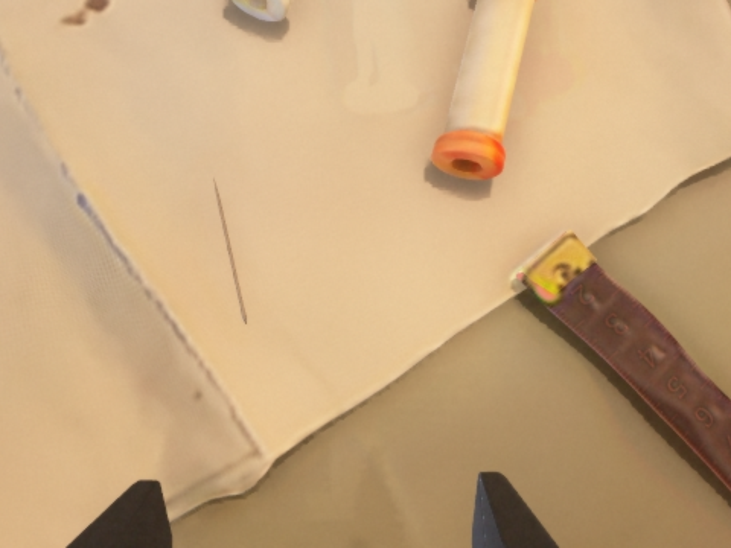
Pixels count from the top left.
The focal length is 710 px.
Question: Give me the direct distance from pixel (134, 419) to the pink measuring tape located at (558, 270). Measure in inches. A rough figure will do.
Answer: 4 in

Question: Can you tell how far the cream thread spool located at (478, 70) is from the camera in inches? A rough figure will do.
Answer: 7 in

Question: Straight-line distance, pixel (392, 356) to the cream thread spool located at (478, 70) in inches? A rough figure will do.
Answer: 3 in

